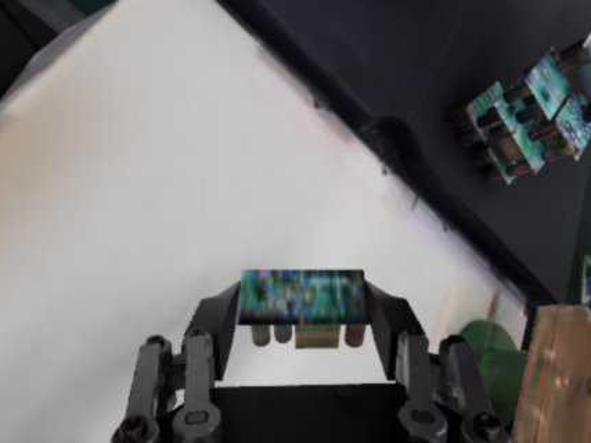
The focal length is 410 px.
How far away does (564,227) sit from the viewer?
15.53 inches

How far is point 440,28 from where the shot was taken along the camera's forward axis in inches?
14.18

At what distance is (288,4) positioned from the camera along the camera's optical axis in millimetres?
278

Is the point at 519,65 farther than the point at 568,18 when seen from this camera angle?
No

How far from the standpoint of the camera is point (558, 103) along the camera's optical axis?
28.7 centimetres

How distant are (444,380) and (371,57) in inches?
9.81

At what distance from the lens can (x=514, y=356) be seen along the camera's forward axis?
304mm

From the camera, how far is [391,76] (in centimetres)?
31.5

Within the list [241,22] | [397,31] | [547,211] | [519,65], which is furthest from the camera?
[519,65]

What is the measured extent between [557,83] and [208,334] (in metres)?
0.300

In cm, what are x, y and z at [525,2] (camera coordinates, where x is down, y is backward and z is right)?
(-24.3, -44.9, 25.4)

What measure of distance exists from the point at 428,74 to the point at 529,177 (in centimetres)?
14.4

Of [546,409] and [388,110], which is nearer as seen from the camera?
[546,409]

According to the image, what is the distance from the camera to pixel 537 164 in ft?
0.995

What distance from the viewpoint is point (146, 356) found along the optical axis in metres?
0.116

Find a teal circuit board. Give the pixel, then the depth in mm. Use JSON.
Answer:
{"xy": [341, 301], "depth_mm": 188}

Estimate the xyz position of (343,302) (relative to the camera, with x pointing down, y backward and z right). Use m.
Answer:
(0.038, -0.188, 0.022)

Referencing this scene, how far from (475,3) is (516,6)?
7.7 cm
